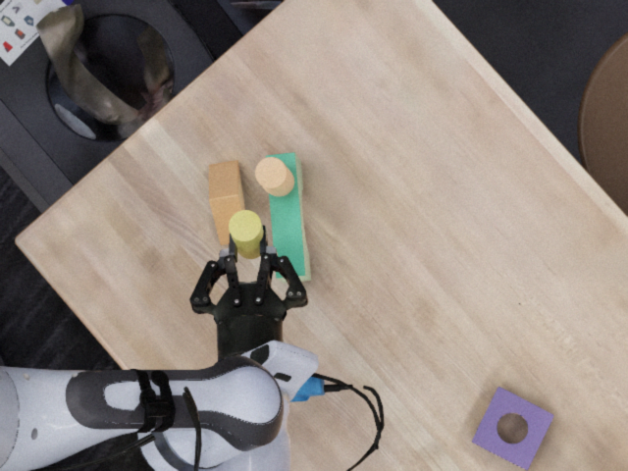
(1) How far away from the viewer does the purple block near [481, 438] sit? (in centimeters) Round it.
Solution: Around 261 centimetres.
(2) Confirm or deny: the purple block near [481, 438] is wider than 10 centimetres. Answer yes or no.
Solution: No.
(3) Depth estimate for the yellow cylinder near [249, 227], please. (in centimeters) Round it.
Solution: Around 249 centimetres.
(4) Let me know the depth of the orange cylinder near [273, 167]. (in centimeters) Round it.
Solution: Around 255 centimetres.
